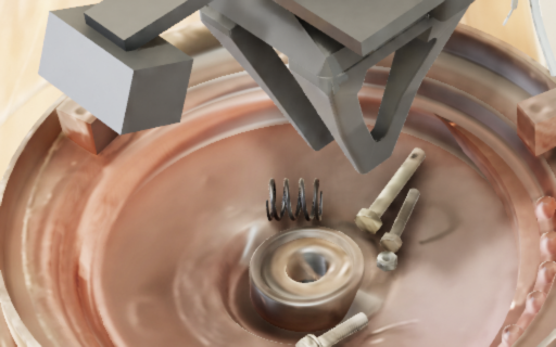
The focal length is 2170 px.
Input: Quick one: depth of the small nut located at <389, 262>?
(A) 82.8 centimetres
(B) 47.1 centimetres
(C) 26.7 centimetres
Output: (A) 82.8 centimetres
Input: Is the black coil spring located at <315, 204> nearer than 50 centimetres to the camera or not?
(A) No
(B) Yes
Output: (A) No
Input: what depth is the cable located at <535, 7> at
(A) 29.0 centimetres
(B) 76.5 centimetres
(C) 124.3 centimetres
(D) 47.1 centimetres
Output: (B) 76.5 centimetres
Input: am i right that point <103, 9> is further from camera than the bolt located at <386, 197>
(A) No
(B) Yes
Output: (A) No
